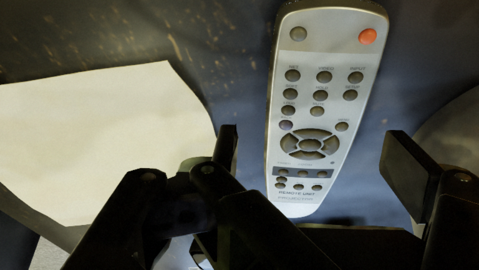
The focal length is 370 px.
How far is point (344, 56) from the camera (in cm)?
15.8
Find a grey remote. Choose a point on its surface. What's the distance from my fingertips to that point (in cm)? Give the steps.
Where the fingertips would meet: pixel (307, 139), depth ~ 17.3 cm
Grey remote: pixel (316, 94), depth ~ 17.2 cm
Ahead = object depth - fingertip depth = 17.2 - 17.3 = -0.1 cm
Right of the fingertips ~ 0.4 cm
Down from the fingertips ~ -2.1 cm
Distance = sqrt(ahead**2 + right**2 + down**2) = sqrt((-0.1)**2 + 0.4**2 + (-2.1)**2) = 2.1 cm
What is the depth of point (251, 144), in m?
0.234
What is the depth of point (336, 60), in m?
0.159
